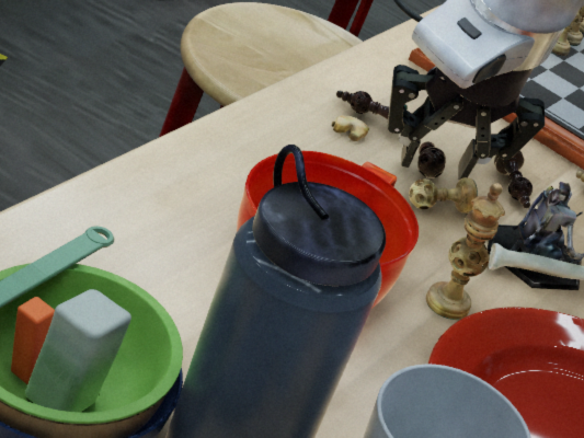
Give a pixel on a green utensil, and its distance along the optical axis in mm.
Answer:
(61, 256), 891 mm

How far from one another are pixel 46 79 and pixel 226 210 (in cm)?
198.4

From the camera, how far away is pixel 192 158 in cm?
114.7

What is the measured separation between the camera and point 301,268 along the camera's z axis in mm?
732

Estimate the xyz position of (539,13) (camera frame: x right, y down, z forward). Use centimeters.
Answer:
(19.1, -15.8, 102.9)

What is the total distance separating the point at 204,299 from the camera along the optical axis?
3.298 feet

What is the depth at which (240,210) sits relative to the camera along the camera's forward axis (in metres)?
1.004

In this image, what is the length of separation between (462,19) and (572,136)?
33.1 centimetres

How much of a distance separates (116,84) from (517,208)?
6.404ft

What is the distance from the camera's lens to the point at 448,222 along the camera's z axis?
1183mm

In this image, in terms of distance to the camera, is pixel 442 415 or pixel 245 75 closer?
pixel 442 415

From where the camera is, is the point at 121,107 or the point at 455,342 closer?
the point at 455,342

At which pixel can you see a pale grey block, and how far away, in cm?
(84,318), 78.8 cm

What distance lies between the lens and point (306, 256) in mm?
728

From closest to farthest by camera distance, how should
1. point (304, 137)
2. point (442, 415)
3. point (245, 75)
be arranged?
point (442, 415), point (304, 137), point (245, 75)

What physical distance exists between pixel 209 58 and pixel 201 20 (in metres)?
0.106

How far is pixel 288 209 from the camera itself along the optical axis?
0.754m

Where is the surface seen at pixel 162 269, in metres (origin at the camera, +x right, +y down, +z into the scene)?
(-0.098, 0.039, 1.018)

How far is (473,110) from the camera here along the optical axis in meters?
1.157
